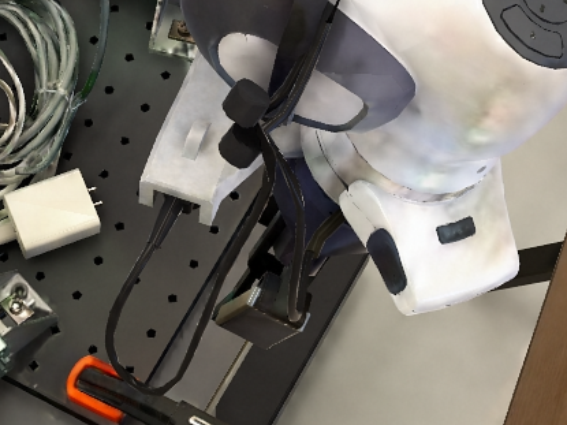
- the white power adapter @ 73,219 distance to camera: 1.44m
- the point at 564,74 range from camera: 1.06m
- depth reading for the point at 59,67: 1.49m
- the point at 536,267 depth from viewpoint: 2.15m
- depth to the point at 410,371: 2.21m
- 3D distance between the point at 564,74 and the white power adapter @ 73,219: 0.46m
